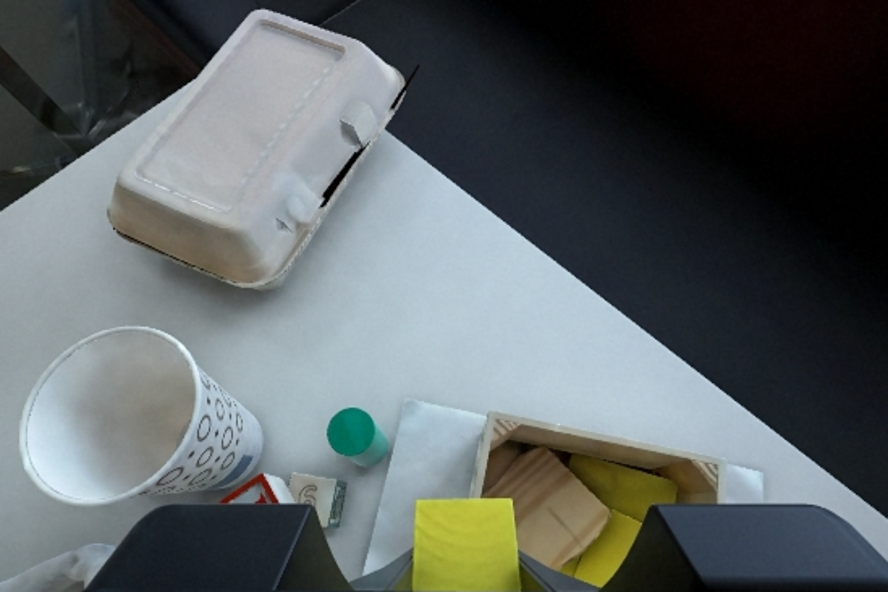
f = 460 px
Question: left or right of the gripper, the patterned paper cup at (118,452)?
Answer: left

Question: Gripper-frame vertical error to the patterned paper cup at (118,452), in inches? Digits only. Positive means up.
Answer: -1.8

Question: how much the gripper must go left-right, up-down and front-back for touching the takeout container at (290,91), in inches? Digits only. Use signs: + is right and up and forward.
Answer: (-4.9, 5.8, 11.2)

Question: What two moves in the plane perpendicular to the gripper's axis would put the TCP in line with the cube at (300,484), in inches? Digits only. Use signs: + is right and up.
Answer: (-3.8, -2.9)

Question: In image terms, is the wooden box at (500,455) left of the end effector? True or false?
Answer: False

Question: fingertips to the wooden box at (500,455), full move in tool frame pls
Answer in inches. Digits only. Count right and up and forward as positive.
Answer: (1.3, -2.8, 5.5)

